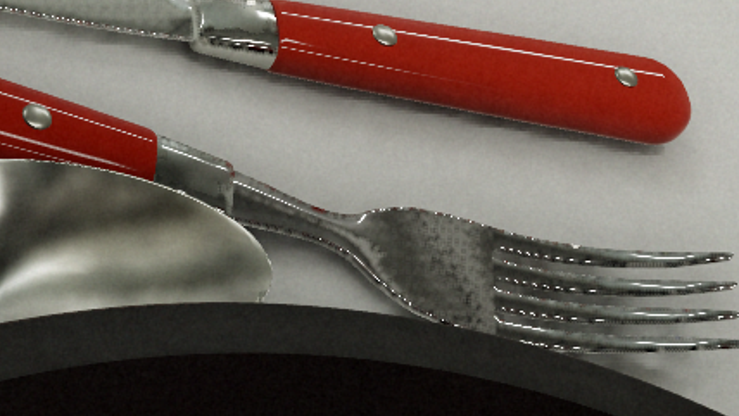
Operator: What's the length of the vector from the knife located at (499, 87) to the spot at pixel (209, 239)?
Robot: 8.7 centimetres
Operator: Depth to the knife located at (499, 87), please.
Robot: 43.7 centimetres
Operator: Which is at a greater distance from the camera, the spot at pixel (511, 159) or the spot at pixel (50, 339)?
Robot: the spot at pixel (511, 159)
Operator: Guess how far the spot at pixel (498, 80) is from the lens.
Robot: 43.8 centimetres
